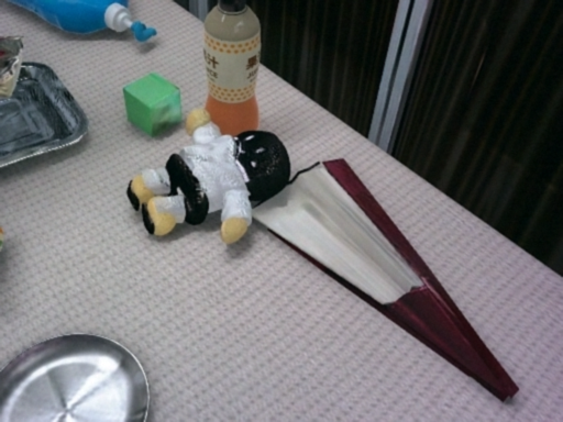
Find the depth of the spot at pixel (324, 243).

About 25.6 inches.

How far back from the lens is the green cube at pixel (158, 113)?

About 28.9 inches.

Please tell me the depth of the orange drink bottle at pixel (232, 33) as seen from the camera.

About 24.7 inches.

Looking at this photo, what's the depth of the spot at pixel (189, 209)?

About 25.3 inches.

